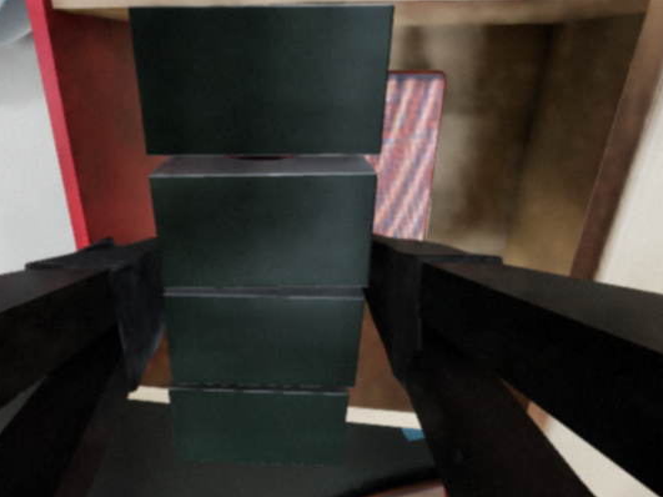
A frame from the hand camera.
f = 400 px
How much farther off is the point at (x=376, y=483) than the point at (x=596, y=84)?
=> 153 mm.
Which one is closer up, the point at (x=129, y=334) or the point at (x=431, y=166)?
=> The point at (x=129, y=334).
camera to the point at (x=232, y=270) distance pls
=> 68 mm.
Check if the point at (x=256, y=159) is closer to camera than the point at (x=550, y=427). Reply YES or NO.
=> YES.
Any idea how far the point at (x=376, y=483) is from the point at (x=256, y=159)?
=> 272 mm.
